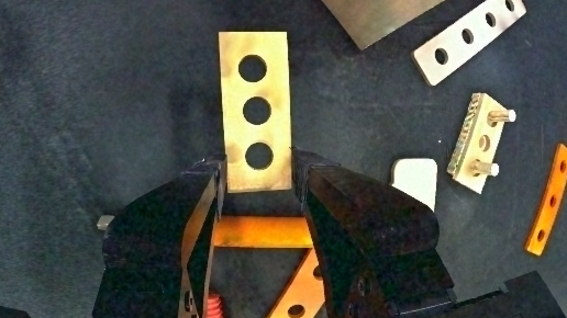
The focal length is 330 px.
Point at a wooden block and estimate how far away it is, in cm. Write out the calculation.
Position in the image: (274, 128)
Endpoints: (252, 32), (260, 190)
Apparent span = sqrt((260 - 252)^2 + (190 - 32)^2) = 158 px
Physical span: about 7.0 cm
Depth = focal length * physical span / apparent span = 330 * 7.0 / 158 = 14.6 cm
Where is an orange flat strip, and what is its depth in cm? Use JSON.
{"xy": [542, 223], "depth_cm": 21.2}
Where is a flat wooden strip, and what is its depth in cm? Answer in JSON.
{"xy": [447, 38], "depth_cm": 19.8}
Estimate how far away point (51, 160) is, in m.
0.209
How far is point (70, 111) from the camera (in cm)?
20.6
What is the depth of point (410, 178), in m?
0.205
